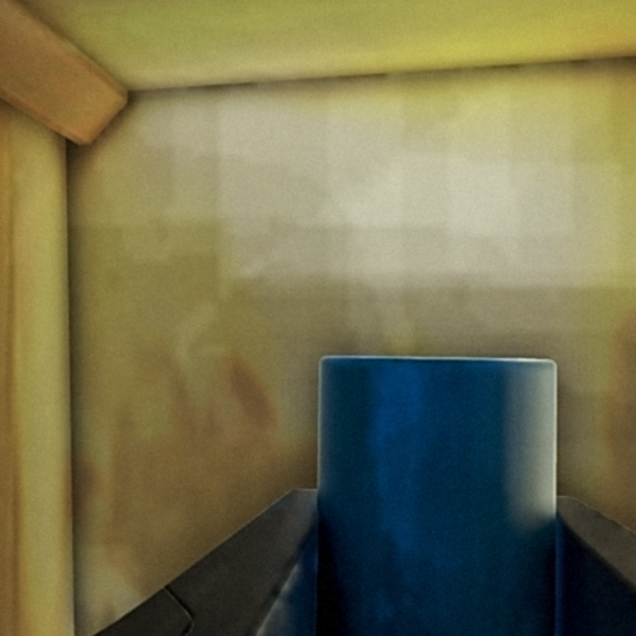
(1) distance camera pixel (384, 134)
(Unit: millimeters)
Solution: Maybe 132 mm.
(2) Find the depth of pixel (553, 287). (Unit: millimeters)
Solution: Estimated at 127 mm.
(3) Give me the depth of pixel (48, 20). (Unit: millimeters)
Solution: Roughly 110 mm.
